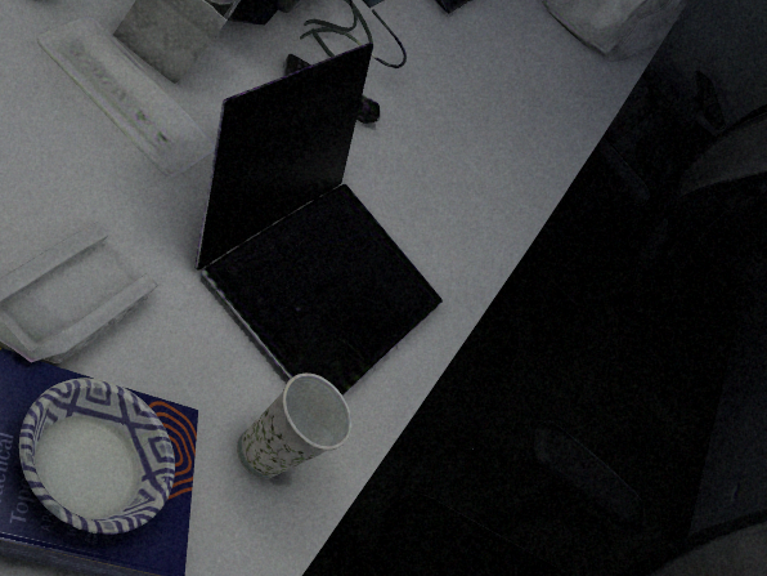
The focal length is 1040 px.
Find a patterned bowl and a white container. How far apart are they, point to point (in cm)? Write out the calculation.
Patterned bowl: pixel (68, 459), depth ≈ 96.6 cm
White container: pixel (19, 302), depth ≈ 104.8 cm
Offset in the image plane ≈ 16.0 cm
Depth offset = 104.8 − 96.6 = 8.2 cm
Total distance = √(offset in the image plane² + depth offset²) = √(16.0² + 8.2²) = 18.0 cm
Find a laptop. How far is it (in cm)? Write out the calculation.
Pixel: (354, 288)
Opposite edges: (264, 83), (347, 391)
Apparent span = √((347 − 264)² + (391 − 83)²) = 319 px
True span ≈ 39.5 cm
Depth = focal length × true span / apparent span = 1040 × 39.5 / 319 = 128.8 cm
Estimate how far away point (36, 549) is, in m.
0.907
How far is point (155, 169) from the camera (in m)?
1.321
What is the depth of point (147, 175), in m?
1.305
